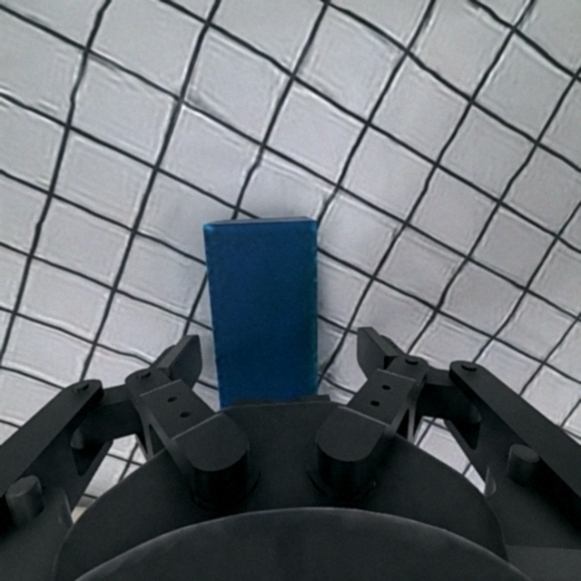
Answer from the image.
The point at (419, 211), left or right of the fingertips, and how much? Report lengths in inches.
3.3 in to the right
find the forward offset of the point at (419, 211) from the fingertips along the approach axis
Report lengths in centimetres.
roughly 2.0 cm
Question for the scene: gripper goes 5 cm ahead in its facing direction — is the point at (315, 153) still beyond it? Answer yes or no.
no
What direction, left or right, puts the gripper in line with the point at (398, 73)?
right
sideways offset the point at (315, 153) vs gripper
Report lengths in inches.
0.8 in to the right
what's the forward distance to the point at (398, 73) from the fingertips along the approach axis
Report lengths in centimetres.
roughly 2.2 cm
